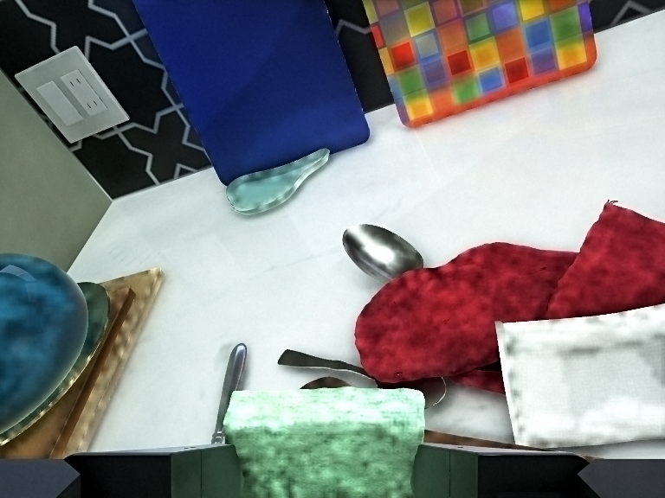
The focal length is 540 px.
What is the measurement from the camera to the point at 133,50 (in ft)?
2.389

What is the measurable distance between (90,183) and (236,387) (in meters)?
0.563

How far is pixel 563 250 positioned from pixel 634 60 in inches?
11.45

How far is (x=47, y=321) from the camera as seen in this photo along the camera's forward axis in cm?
48.9

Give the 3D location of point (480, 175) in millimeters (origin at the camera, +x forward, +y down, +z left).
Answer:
(550, -76, -152)

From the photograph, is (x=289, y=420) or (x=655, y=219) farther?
(x=655, y=219)

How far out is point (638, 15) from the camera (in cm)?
64.3

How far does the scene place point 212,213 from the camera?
0.730m

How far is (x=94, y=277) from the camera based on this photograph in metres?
0.738

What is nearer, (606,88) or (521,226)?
(521,226)

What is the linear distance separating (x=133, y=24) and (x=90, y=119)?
171mm

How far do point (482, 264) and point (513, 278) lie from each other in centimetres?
3.8

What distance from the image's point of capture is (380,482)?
193mm

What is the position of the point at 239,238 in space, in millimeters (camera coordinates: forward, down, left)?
(655, -13, 113)

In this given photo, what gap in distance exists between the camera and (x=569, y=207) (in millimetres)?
467

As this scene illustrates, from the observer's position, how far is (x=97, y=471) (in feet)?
0.426

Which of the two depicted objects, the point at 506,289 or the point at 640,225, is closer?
the point at 640,225

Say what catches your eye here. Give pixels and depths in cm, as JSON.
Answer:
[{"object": "wooden board", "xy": [151, 278], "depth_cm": 64.8}, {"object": "metal spoon", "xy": [390, 255], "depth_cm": 49.8}, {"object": "light teal dish", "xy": [249, 197], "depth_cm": 70.8}]
